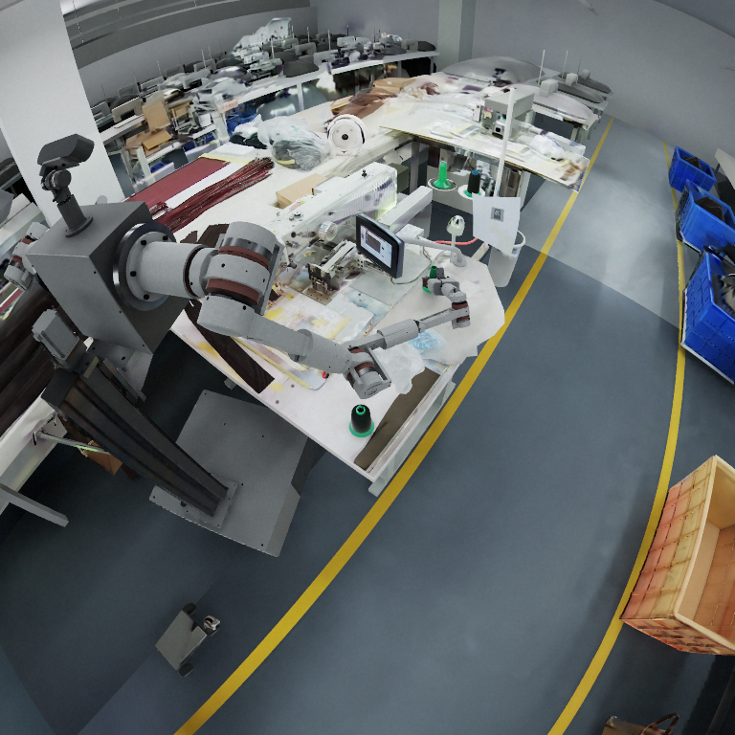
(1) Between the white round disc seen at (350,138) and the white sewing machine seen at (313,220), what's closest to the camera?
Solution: white sewing machine
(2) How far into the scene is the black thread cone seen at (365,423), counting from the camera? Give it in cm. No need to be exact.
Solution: 96
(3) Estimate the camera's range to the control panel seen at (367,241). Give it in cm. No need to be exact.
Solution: 114
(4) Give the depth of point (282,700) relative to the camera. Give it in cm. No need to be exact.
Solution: 113
